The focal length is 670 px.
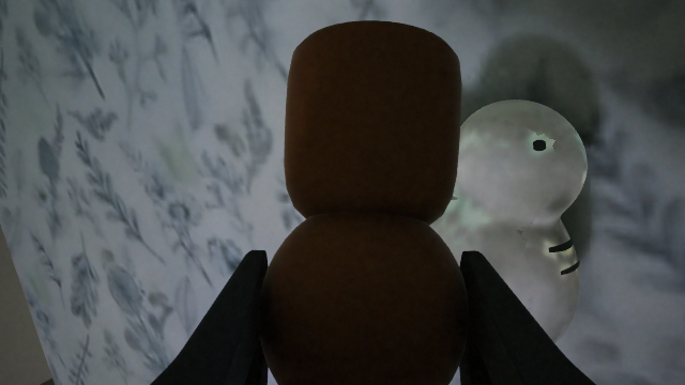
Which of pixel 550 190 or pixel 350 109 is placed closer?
pixel 350 109

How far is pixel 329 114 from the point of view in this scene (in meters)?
0.108

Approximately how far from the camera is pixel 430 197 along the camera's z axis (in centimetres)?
10.9

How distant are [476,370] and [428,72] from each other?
0.050 meters

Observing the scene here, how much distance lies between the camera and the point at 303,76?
0.371 ft

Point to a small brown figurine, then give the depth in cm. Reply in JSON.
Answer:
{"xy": [352, 139], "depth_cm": 10.5}

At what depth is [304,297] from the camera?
10.0 centimetres

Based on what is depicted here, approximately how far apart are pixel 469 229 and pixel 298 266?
0.220ft

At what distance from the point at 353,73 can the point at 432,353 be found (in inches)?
1.79

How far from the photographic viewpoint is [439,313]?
0.101m

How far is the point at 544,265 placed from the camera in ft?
0.511

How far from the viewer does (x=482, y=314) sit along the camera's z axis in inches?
4.03

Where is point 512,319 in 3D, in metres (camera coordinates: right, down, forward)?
(0.025, 0.018, 0.096)

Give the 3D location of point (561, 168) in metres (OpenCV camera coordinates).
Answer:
(0.049, -0.005, 0.151)

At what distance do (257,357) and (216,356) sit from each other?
26 mm

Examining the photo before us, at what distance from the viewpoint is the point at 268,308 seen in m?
0.106

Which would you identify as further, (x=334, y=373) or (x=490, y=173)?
(x=490, y=173)

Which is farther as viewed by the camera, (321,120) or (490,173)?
(490,173)
